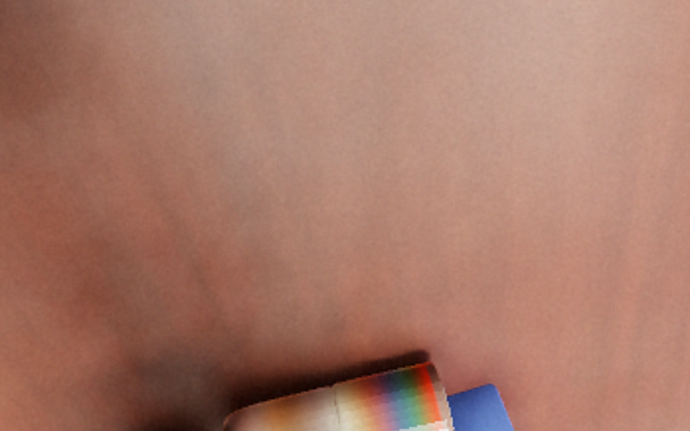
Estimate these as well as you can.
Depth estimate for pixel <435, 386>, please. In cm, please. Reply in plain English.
18.9 centimeters.
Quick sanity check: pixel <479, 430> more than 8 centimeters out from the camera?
Yes
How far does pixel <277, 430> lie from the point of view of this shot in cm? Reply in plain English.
It's 18.7 centimeters away.
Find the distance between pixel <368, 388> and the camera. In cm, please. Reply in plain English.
About 19.1 centimeters.
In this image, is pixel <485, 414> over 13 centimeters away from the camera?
Yes
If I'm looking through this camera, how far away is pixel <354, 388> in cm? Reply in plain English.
Approximately 19.2 centimeters.
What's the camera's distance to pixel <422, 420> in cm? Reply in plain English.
18.7 centimeters.
